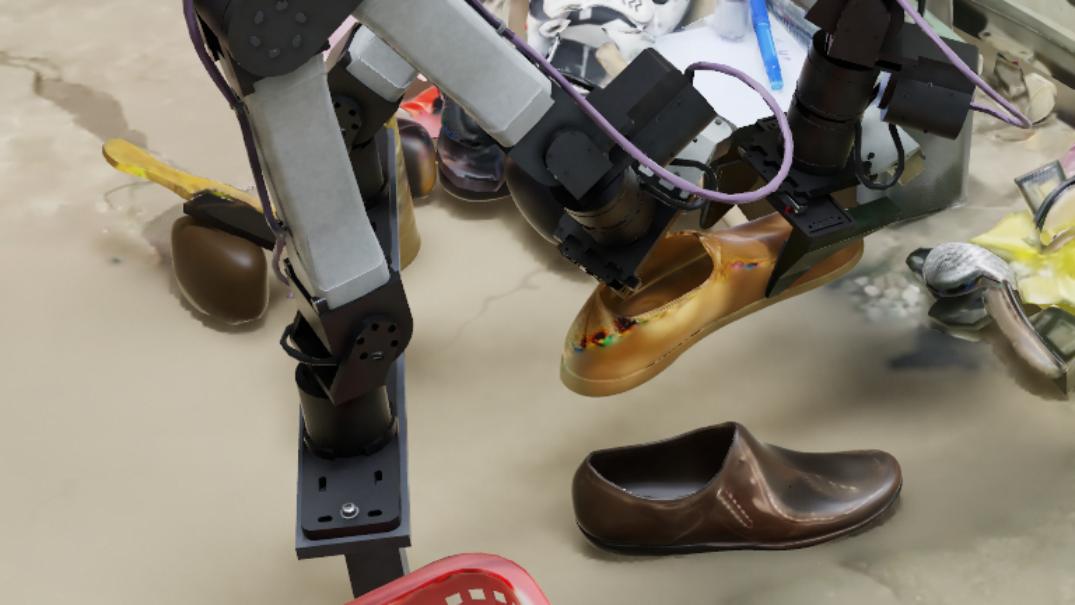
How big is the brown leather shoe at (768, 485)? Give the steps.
True size ≈ 26.7 cm
Edge pixels: (571, 494), (902, 479)
Size in pixels = sqrt((902 - 571)^2 + (494 - 479)^2) = 331 px
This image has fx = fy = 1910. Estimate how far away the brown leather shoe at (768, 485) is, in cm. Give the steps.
Distance from the camera = focal length * true size / size in pixels = 1910 * 26.7 / 331 = 154.1 cm
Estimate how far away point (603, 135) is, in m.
1.343
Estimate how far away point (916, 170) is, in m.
1.564
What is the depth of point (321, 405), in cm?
134.9
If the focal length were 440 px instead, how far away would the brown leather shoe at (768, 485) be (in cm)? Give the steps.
Distance from the camera = focal length * true size / size in pixels = 440 * 26.7 / 331 = 35.5 cm
